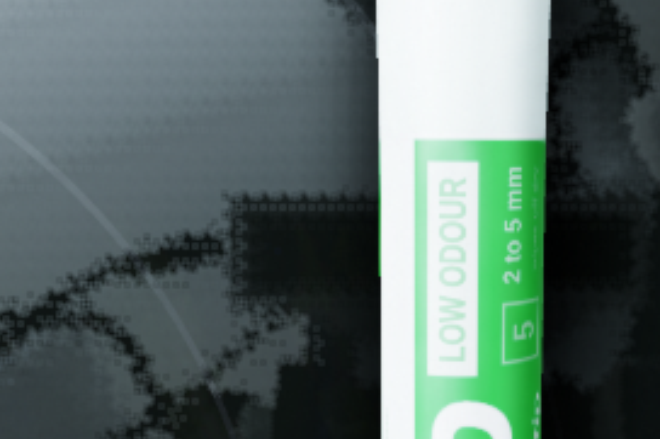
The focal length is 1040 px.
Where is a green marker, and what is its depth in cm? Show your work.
Position in the image: (484, 105)
Endpoints: (380, 335), (540, 335)
Size in pixels = 540 - 380 = 160 px
Actual size ≈ 1.7 cm
Distance from the camera = focal length × actual size / size in pixels = 1040 × 1.7 / 160 = 11.1 cm
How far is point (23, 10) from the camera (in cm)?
12.1
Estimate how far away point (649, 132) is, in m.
0.123
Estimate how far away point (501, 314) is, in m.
0.108
